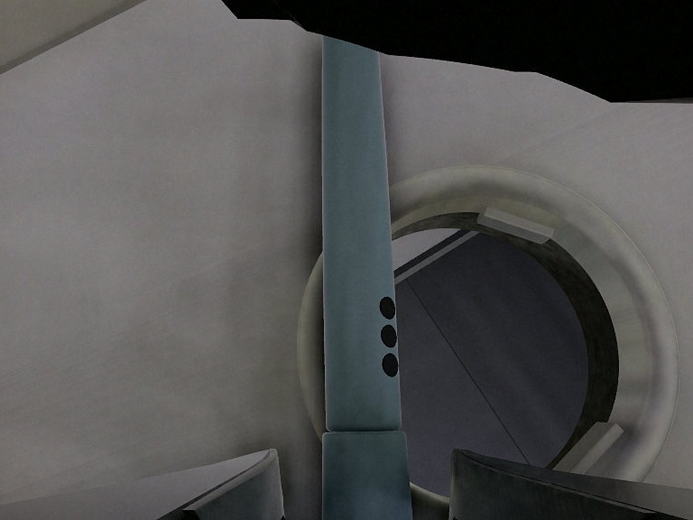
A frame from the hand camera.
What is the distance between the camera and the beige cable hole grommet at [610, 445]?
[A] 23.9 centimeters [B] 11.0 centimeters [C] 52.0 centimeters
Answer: B
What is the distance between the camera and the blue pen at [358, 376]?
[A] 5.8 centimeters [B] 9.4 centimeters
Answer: B
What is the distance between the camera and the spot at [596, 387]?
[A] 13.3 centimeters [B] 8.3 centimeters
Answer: A
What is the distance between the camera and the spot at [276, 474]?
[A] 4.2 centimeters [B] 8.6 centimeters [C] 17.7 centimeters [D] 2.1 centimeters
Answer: B
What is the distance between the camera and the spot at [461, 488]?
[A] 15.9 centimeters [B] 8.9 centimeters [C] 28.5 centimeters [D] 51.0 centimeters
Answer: B
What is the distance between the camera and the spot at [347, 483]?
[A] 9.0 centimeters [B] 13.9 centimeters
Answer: A
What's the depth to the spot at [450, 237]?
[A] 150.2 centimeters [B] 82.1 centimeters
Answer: B
